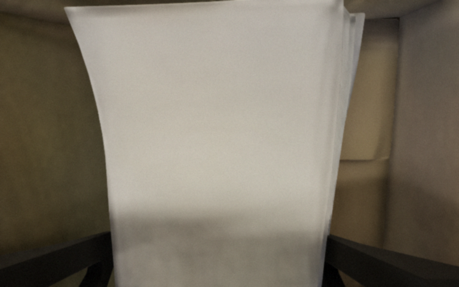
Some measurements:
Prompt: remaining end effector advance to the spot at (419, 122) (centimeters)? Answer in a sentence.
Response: Along where the gripper points, the separation between its tips and the spot at (419, 122) is 0.9 cm.

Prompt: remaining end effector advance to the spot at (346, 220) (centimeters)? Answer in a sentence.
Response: Along where the gripper points, the separation between its tips and the spot at (346, 220) is 4.5 cm.

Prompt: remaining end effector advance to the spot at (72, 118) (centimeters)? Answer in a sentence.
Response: Along where the gripper points, the separation between its tips and the spot at (72, 118) is 1.3 cm.

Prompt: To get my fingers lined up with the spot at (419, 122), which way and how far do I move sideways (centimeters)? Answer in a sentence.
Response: The sideways correction needed to align the end effector with the spot at (419, 122) is 8.9 cm to the right.

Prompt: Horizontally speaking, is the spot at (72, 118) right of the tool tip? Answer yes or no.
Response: No

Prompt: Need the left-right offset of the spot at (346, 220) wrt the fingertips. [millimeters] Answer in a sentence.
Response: Lining my fingers up with the spot at (346, 220) takes a sideways move of 75 mm to the right.

